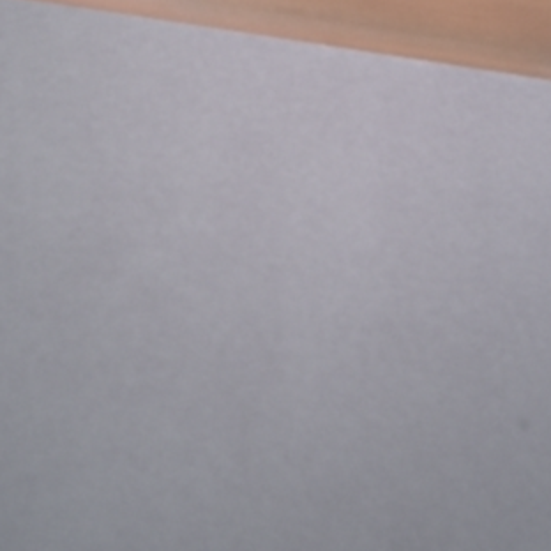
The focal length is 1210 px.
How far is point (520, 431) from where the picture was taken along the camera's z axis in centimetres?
23.6

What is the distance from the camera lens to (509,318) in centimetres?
24.9

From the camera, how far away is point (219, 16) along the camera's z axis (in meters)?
0.30

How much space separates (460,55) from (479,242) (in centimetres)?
7.3

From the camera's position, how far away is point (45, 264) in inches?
9.33

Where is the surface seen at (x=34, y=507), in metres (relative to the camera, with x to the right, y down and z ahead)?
(-0.042, 0.040, 0.212)

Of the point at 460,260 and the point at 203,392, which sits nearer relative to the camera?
the point at 203,392

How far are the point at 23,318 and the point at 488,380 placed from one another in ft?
0.30

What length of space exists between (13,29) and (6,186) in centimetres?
4.3

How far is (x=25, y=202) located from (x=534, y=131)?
11.7 cm

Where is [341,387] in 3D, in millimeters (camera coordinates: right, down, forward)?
(13, 21, 234)

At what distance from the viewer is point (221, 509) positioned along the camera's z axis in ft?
0.71

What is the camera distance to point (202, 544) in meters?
0.21

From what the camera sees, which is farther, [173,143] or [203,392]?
[173,143]

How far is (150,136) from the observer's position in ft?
0.84

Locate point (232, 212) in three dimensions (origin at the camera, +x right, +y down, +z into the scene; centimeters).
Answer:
(-0.9, -1.3, 25.1)

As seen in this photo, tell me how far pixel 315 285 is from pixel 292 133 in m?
0.04

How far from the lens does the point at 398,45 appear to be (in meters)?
0.31

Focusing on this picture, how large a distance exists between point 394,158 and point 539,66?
7.1 cm

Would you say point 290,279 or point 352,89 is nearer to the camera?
point 290,279

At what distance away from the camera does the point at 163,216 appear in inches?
9.75
